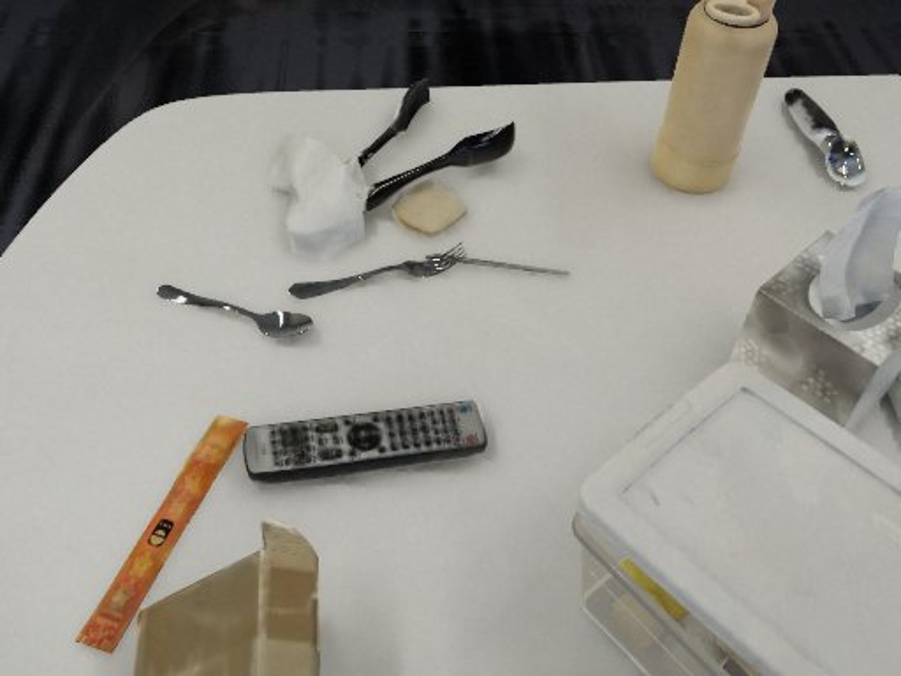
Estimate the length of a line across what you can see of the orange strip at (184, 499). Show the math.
Actual size: about 21.6 cm
Edges: (93, 647), (234, 419)
Size in pixels = sqrt((234 - 93)^2 + (647 - 419)^2) = 268 px
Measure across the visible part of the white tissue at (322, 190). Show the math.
Actual size: about 8.1 cm
Edges: (292, 201), (364, 177)
Size in pixels = sqrt((364 - 292)^2 + (201 - 177)^2) = 76 px
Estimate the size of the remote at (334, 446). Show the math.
Actual size: about 20.4 cm
Edges: (244, 457), (485, 428)
Size in pixels = sqrt((485 - 244)^2 + (457 - 428)^2) = 243 px
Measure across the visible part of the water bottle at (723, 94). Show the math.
Actual size: about 8.8 cm
Edges: (672, 81), (754, 103)
Size in pixels = sqrt((754 - 672)^2 + (103 - 81)^2) = 85 px
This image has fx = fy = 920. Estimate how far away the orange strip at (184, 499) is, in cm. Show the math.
Depth = focal length * actual size / size in pixels = 920 * 21.6 / 268 = 74.1 cm
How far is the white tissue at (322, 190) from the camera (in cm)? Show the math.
Depth = focal length * actual size / size in pixels = 920 * 8.1 / 76 = 98.1 cm
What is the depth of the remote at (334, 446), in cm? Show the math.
Depth = focal length * actual size / size in pixels = 920 * 20.4 / 243 = 77.2 cm
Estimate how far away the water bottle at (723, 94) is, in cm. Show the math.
Depth = focal length * actual size / size in pixels = 920 * 8.8 / 85 = 95.2 cm
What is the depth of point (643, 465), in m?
0.65
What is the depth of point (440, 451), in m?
0.77
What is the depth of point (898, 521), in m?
0.63
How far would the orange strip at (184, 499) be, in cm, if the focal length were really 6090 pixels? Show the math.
Depth = focal length * actual size / size in pixels = 6090 * 21.6 / 268 = 490.8 cm
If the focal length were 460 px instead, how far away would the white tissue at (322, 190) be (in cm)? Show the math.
Depth = focal length * actual size / size in pixels = 460 * 8.1 / 76 = 49.0 cm
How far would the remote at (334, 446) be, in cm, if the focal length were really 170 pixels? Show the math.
Depth = focal length * actual size / size in pixels = 170 * 20.4 / 243 = 14.3 cm
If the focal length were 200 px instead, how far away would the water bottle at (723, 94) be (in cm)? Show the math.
Depth = focal length * actual size / size in pixels = 200 * 8.8 / 85 = 20.7 cm
